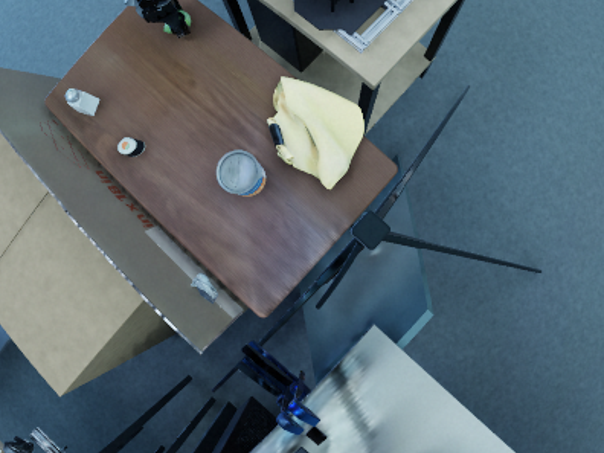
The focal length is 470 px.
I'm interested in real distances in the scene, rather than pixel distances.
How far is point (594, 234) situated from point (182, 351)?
1447mm

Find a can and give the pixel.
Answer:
(241, 168)

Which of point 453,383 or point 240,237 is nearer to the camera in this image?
point 240,237

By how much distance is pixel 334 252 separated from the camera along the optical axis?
1266mm

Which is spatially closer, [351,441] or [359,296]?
[351,441]

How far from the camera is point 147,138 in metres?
0.777

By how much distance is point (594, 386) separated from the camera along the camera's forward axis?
4.467 feet

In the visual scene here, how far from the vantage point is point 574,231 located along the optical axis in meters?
1.391

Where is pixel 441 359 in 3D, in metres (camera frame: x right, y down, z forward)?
(0.447, 0.424, 1.403)

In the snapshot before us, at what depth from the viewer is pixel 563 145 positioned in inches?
55.27

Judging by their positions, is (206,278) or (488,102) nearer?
(206,278)

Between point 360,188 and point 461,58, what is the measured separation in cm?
95.8

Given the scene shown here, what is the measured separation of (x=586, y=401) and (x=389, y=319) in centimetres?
113.0

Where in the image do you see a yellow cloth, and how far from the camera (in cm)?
[314, 121], 73.7 cm

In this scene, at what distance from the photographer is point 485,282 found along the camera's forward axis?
1404mm

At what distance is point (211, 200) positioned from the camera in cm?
76.5

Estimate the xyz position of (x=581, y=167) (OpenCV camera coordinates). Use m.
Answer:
(0.967, -0.196, 1.397)

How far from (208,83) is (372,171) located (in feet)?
1.061

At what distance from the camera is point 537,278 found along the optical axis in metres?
1.393
